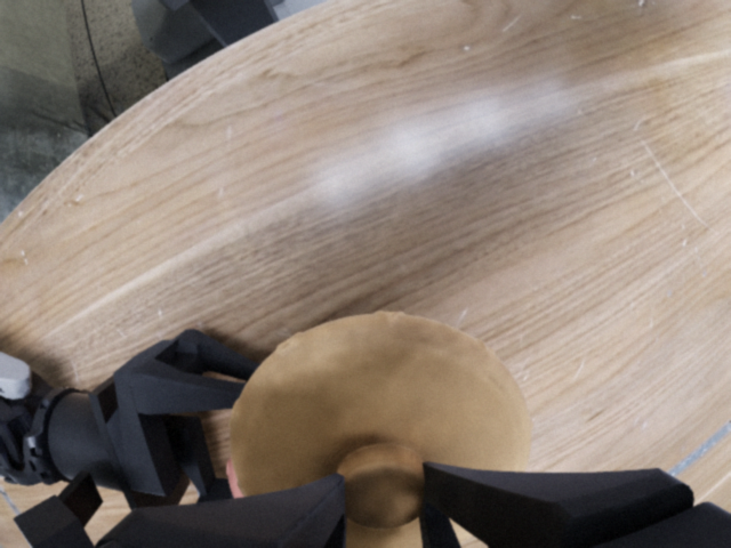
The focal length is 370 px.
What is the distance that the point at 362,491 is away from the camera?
0.085m

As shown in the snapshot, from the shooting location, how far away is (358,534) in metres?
0.098

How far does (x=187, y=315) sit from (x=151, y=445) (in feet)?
0.311

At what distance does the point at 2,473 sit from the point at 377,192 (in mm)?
318

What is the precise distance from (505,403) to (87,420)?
0.203m

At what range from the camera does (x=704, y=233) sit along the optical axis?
0.668 feet

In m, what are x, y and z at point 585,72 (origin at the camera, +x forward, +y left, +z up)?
(0.190, -0.144, 0.132)

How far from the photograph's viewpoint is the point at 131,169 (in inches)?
8.00

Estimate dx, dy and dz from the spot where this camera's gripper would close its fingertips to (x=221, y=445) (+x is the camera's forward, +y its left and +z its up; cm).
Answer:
(13.5, 10.8, -6.0)

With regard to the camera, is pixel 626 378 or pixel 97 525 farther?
pixel 97 525

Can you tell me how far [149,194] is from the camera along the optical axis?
0.206 metres

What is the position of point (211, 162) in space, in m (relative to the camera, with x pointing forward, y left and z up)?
(0.203, 0.092, 0.066)

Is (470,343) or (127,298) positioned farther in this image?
(127,298)

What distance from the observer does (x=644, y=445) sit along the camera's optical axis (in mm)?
232

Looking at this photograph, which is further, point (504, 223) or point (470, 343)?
point (504, 223)

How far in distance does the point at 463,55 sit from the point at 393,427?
20.4cm

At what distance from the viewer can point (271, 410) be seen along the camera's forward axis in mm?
92

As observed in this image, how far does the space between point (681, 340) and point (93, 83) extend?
65.44 inches

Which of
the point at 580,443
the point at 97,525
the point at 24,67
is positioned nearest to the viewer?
the point at 580,443

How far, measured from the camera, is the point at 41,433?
5.52 inches

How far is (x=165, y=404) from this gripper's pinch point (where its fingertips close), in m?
0.100

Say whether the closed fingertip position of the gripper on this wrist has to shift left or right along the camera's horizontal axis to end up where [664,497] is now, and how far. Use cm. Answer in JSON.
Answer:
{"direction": "right", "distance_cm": 2.7}

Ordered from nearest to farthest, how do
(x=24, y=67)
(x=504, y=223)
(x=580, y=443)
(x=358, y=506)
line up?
(x=358, y=506)
(x=504, y=223)
(x=580, y=443)
(x=24, y=67)

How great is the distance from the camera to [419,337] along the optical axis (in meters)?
0.090

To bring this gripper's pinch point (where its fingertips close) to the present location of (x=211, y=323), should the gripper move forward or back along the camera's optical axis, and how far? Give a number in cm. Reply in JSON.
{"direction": "forward", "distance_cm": 12.1}

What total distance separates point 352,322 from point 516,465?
0.215 ft

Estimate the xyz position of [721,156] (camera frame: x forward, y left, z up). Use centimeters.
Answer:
(19.3, -29.0, 9.5)
